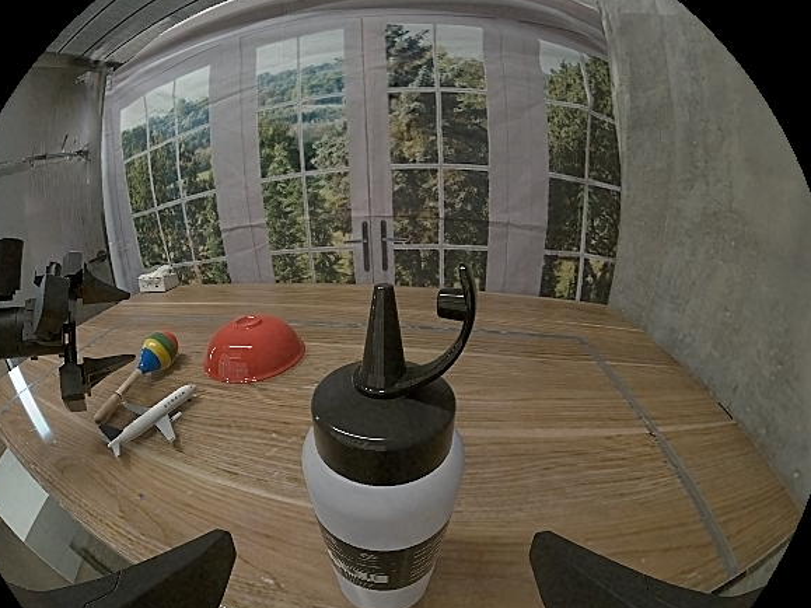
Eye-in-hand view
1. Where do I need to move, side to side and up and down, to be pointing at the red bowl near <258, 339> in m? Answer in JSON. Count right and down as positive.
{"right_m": -0.172, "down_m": -0.038}
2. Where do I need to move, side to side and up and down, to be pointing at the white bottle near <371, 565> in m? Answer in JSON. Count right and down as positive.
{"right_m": -0.005, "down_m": 0.031}
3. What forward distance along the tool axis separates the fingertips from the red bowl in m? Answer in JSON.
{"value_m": 0.331}
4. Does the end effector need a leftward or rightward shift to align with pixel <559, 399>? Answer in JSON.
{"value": "right"}
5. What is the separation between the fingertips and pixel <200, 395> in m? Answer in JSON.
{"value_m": 0.371}
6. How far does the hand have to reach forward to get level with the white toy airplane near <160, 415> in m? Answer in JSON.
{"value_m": 0.217}
